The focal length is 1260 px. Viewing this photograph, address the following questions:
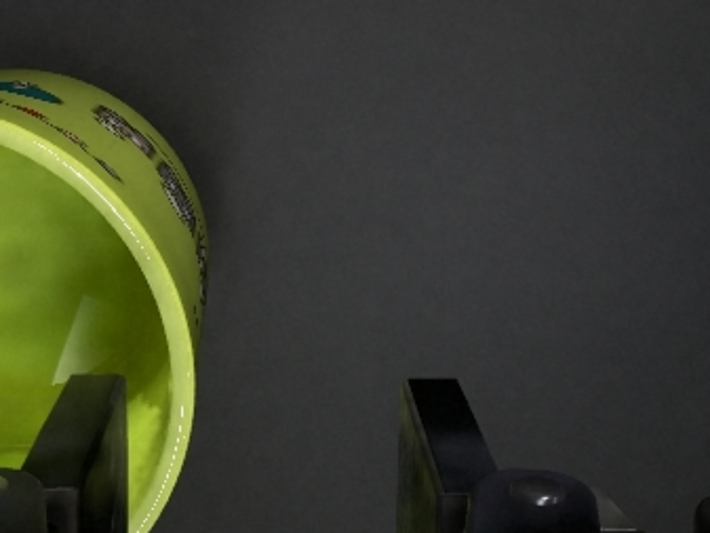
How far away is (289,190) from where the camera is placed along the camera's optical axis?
28.2 cm

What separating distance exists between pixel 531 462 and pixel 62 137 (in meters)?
0.154

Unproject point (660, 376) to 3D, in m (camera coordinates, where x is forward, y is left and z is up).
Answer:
(0.298, -0.071, -0.025)

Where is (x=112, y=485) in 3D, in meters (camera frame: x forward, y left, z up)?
(0.141, 0.027, -0.025)

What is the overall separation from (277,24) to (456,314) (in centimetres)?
7.7

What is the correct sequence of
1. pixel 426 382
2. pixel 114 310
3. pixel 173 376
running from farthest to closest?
pixel 114 310 > pixel 173 376 > pixel 426 382

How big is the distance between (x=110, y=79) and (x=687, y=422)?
0.155 metres

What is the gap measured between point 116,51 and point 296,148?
45 mm

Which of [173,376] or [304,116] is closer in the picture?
[173,376]

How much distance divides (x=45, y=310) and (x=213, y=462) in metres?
0.054

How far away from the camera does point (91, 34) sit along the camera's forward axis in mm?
271

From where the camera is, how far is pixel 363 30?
0.276 meters

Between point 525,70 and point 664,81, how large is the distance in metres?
0.031

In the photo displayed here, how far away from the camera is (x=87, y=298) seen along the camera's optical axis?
0.275 meters

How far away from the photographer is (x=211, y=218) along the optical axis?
28.2 centimetres

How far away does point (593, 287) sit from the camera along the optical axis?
11.51 inches

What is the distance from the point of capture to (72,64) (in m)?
0.272

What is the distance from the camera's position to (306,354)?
0.953 ft

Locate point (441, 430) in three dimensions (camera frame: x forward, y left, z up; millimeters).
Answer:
(137, -9, -18)

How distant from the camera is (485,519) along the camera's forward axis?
10.7 cm

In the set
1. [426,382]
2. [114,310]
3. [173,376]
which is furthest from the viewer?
[114,310]

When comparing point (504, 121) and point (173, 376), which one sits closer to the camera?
point (173, 376)
